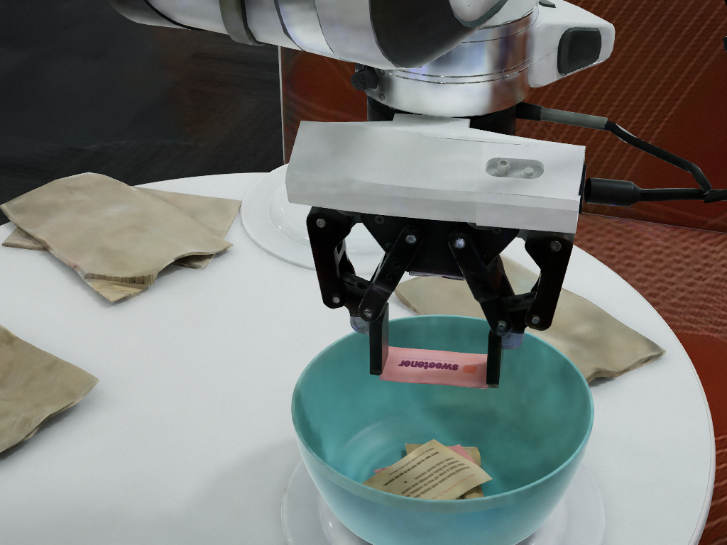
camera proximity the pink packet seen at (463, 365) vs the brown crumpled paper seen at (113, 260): The pink packet.
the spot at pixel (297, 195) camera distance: 25.7 inches.
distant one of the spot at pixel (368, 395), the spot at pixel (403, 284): The spot at pixel (403, 284).
